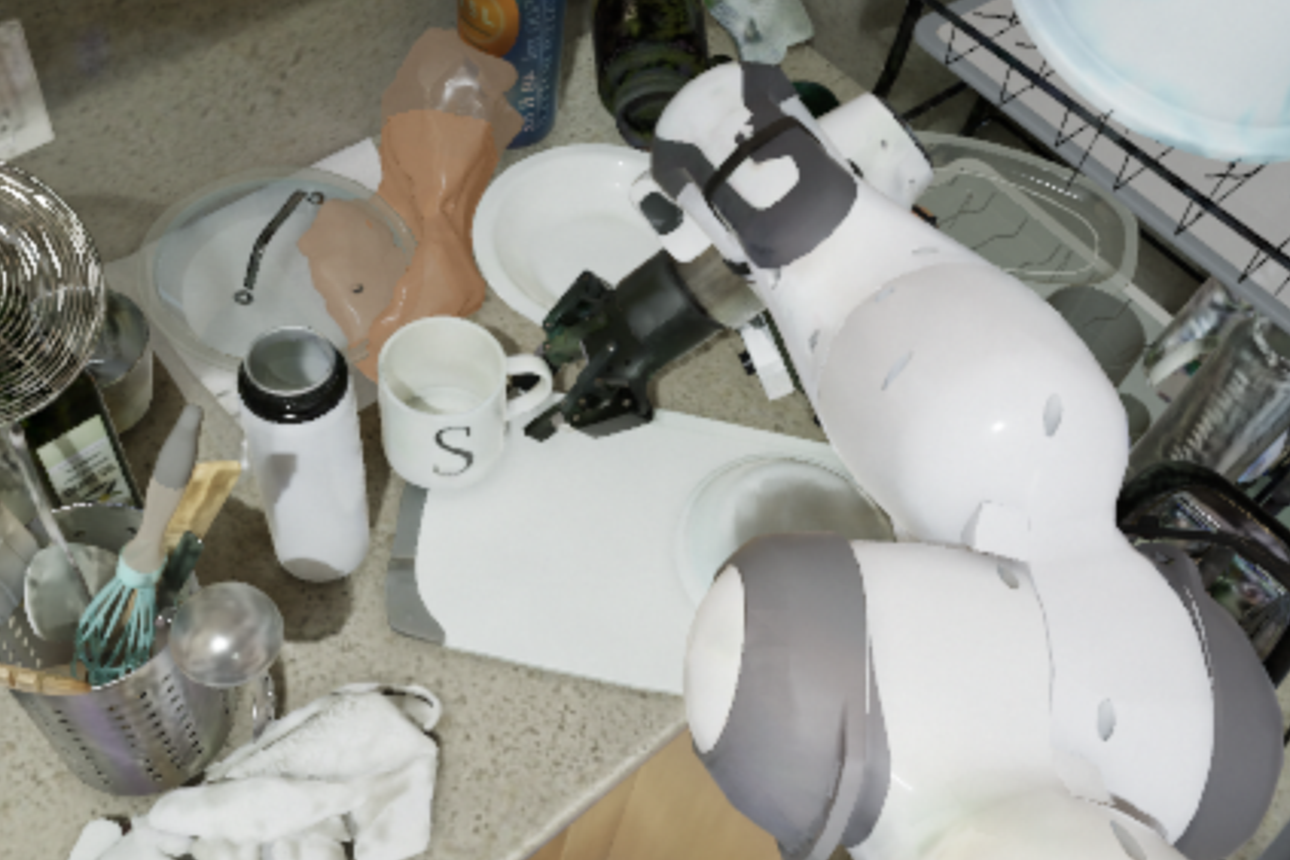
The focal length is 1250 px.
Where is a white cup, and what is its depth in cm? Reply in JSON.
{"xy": [440, 388], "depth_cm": 100.5}
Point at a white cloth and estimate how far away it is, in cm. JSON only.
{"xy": [285, 834], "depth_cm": 76.7}
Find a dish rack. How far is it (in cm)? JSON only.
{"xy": [1212, 224], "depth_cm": 87.3}
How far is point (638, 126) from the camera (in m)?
1.194
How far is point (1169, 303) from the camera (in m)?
1.146
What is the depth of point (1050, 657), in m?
0.421
